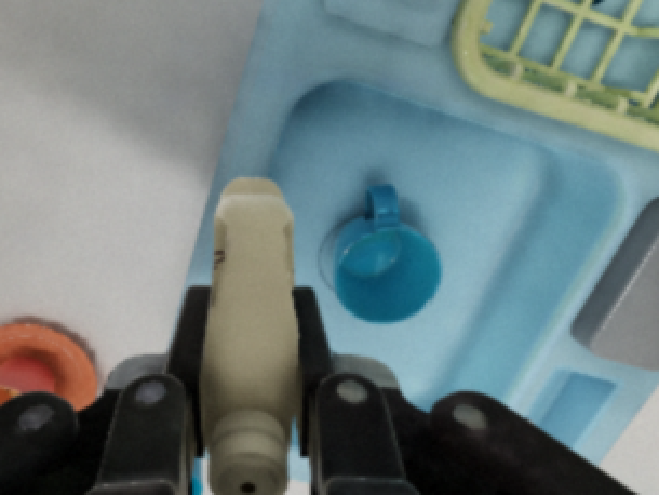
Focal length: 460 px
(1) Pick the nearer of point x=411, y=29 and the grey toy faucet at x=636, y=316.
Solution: It's point x=411, y=29.
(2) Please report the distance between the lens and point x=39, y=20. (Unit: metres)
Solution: The camera is 0.24 metres from point x=39, y=20.
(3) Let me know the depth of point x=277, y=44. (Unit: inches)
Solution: The camera is 7 inches from point x=277, y=44.
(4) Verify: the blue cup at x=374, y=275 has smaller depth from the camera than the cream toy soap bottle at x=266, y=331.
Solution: nope
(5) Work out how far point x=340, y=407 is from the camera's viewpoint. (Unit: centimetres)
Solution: About 8 centimetres from the camera.
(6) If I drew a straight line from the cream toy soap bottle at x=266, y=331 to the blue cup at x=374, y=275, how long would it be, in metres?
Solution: ~0.21 metres
